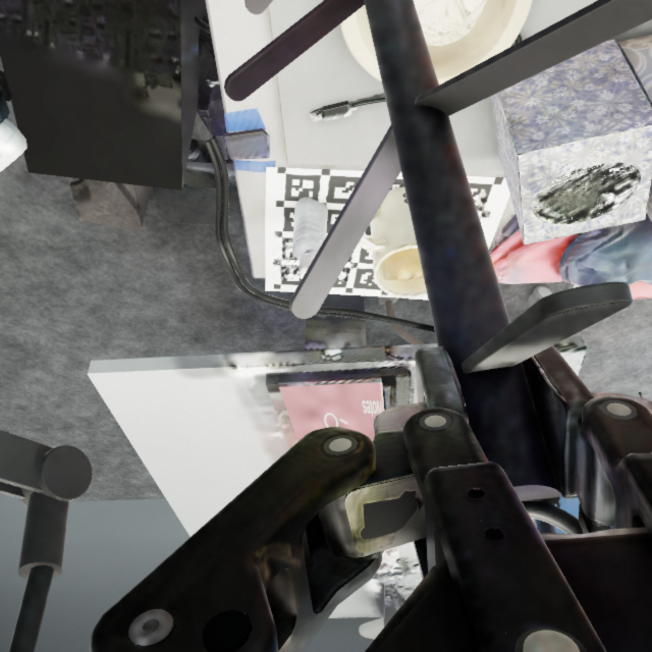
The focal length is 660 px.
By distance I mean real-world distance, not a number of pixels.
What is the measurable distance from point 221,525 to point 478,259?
10.6cm

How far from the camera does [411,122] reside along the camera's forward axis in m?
0.21

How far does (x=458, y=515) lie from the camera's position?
0.09m

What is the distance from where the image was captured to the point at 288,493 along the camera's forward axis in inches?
4.18

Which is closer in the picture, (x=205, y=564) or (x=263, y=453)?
(x=205, y=564)

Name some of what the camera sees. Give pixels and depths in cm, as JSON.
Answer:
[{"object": "dark stand", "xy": [436, 183], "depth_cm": 19.3}]

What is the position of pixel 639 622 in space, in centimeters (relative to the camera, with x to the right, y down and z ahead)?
(3.7, 3.5, 7.9)

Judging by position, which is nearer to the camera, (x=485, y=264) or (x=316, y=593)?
(x=316, y=593)

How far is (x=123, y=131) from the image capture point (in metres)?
1.02

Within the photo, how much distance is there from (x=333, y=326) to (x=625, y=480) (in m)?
1.11

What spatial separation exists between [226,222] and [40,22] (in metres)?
0.44

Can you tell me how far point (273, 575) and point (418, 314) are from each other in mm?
2046

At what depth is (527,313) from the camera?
3.71 inches

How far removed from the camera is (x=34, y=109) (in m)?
0.98

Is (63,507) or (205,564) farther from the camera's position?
(63,507)

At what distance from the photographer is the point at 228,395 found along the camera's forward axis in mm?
1096

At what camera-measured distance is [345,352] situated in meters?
1.03

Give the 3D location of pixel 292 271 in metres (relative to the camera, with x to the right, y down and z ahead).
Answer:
(-0.043, -0.071, 0.854)
